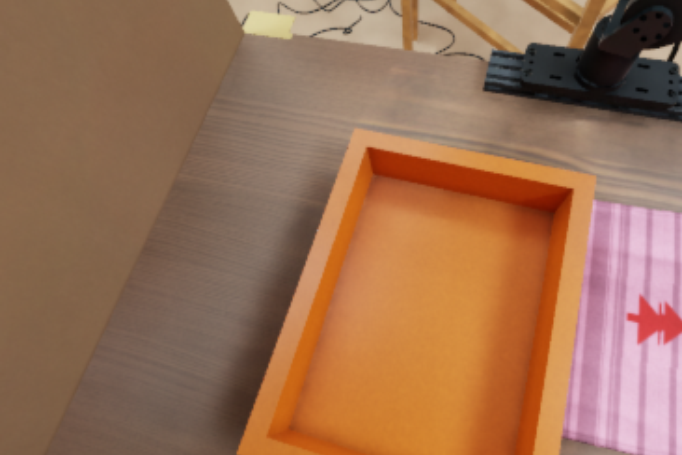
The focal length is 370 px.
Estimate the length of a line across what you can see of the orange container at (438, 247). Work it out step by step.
Real size ≈ 28.5 cm
Edges: (300, 276), (570, 367)
Size in the image = sqrt((570 - 300)^2 + (367 - 276)^2) = 285 px
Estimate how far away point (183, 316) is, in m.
0.461
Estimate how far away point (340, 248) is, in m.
0.437
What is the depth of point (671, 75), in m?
0.489
